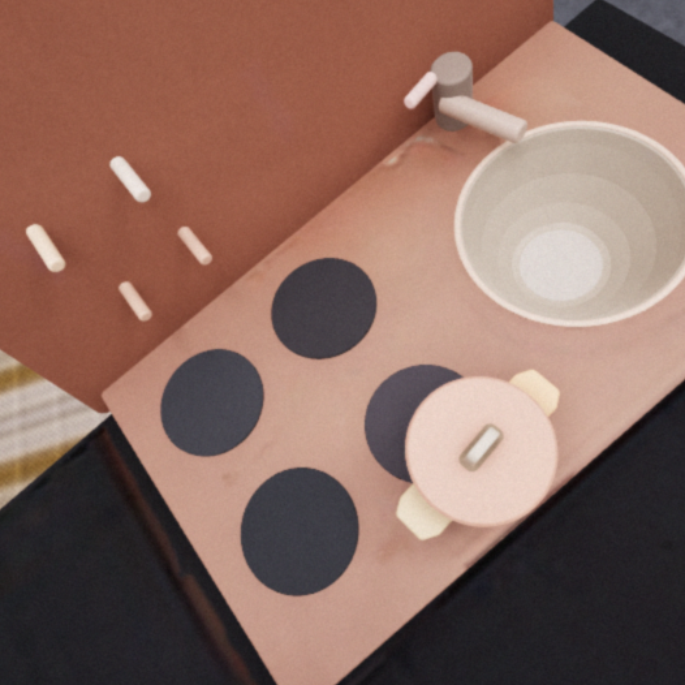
Query: Is it the case that the pink pot lid located at x=491, y=478 lies farther from the camera than the spot at pixel x=123, y=637? (yes/no)
Result: no
Query: Is it the case that the spot at pixel x=134, y=142 lies farther from the camera than the spot at pixel x=496, y=302? (yes/no)
Result: no
Query: Is it the case that the spot at pixel x=211, y=107 lies farther from the camera than the spot at pixel x=485, y=311? (yes/no)
Result: no
Query: Estimate, in the real 3D scene, the distance from the spot at pixel x=134, y=142 to the pink pot lid located at x=491, y=478. Use cm. Number only.
Result: 32.3
Query: I want to know how far the spot at pixel x=34, y=327 is from the camera. Use cm. Number only.
Result: 43.4
Query: what depth is the spot at pixel x=261, y=649 at
Use cm. Number only.
Result: 41.9
